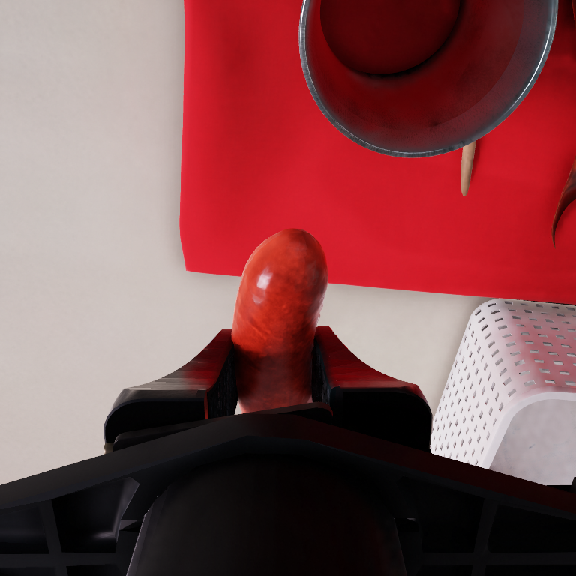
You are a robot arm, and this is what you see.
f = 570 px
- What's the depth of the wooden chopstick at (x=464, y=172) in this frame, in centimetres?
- About 27.4cm.
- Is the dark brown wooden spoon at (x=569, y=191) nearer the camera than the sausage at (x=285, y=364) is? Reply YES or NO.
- NO
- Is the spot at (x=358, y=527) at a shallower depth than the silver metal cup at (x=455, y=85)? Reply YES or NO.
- YES
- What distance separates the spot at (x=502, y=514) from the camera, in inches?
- That's 4.9in.
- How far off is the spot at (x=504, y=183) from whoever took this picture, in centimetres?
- 27.8cm.
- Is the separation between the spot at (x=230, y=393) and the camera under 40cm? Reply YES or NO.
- YES
